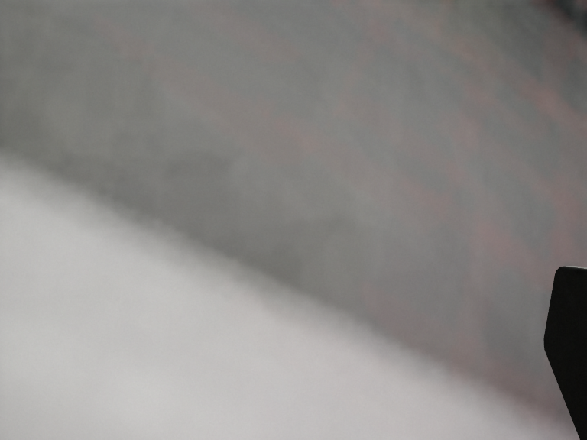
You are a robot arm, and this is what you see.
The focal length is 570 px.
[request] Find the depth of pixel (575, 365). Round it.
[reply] 8 centimeters.
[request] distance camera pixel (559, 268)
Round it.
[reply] 8 centimeters.
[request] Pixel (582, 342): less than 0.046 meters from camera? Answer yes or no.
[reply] No.
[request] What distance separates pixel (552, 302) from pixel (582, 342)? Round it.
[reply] 1 centimeter.
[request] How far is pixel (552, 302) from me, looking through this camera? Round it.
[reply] 9 centimeters.
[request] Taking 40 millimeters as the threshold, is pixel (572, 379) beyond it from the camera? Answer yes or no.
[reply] Yes.
